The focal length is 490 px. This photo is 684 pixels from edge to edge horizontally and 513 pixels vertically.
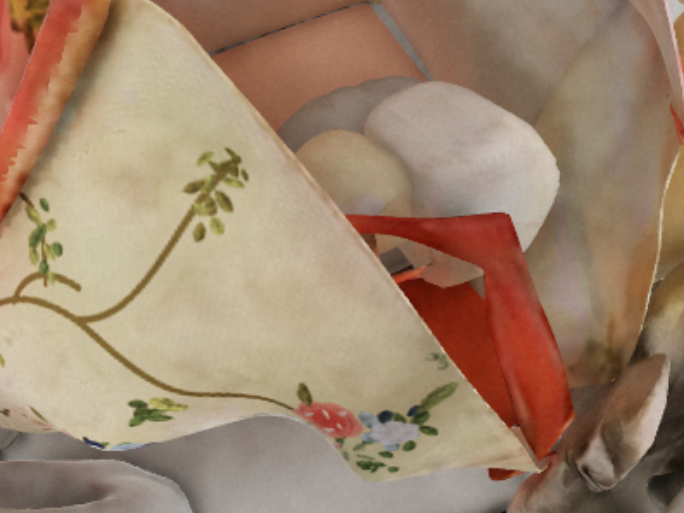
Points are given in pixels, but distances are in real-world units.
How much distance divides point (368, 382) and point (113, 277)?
6.7cm

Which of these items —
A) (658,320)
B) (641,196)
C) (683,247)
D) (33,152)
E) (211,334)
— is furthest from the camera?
(683,247)

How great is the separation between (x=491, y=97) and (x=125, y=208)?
0.251 metres

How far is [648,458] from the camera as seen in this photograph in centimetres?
17.4

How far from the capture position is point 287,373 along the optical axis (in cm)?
11.4

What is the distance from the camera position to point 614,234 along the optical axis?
0.160m

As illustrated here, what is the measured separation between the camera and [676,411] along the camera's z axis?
0.533 ft

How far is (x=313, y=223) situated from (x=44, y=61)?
0.194ft

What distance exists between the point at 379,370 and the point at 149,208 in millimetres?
63

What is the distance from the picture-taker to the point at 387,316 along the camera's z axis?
0.322 ft

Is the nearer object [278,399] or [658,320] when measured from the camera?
[278,399]

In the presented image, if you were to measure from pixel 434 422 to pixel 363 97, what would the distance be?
0.592 ft

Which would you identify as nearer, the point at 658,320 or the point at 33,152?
the point at 33,152

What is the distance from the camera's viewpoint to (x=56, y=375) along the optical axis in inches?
4.77

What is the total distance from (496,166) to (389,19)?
0.977 ft

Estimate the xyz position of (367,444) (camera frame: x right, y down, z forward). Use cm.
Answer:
(0.7, 4.9, 12.0)

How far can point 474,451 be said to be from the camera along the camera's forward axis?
12.5 centimetres

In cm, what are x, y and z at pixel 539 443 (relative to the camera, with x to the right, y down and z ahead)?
(7.1, 6.6, 15.7)

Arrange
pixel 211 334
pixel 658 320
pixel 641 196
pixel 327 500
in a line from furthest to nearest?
pixel 327 500 → pixel 658 320 → pixel 641 196 → pixel 211 334

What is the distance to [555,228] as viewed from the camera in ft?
0.670

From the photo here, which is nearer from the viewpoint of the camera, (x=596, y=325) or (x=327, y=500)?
(x=596, y=325)

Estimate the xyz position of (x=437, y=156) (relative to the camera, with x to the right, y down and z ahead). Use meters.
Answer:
(0.033, -0.034, 0.163)

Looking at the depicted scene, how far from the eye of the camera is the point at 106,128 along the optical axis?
0.298 feet
